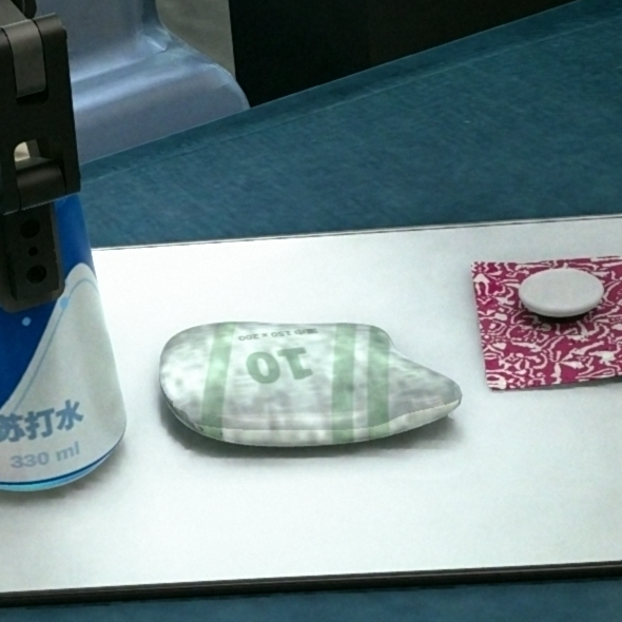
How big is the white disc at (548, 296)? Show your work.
Real size ≈ 2.9 cm
Edge pixels: (518, 296), (602, 296)
Apparent size = 602 - 518 = 84 px
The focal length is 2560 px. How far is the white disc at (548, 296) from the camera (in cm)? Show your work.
Distance = focal length * real size / apparent size = 2560 * 2.9 / 84 = 88.4 cm
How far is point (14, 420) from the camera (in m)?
0.824
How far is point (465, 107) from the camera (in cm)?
107.4
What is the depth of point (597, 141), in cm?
103.2
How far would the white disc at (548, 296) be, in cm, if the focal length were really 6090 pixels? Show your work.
Distance = focal length * real size / apparent size = 6090 * 2.9 / 84 = 210.2 cm
